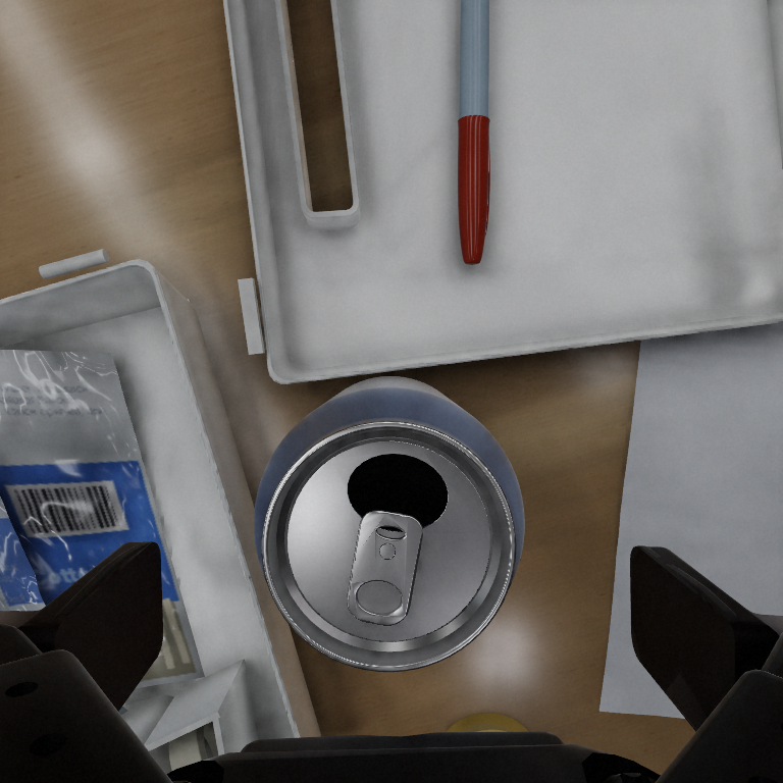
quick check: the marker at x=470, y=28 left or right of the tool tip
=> Right
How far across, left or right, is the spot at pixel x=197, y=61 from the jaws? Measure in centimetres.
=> Left: 7.8 centimetres
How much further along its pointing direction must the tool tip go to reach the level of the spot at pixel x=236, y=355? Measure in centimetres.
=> 12.0 centimetres
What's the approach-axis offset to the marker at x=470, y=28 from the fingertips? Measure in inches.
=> 4.2 inches
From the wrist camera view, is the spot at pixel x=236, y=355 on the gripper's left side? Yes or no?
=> Yes
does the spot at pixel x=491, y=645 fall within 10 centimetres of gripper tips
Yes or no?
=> No
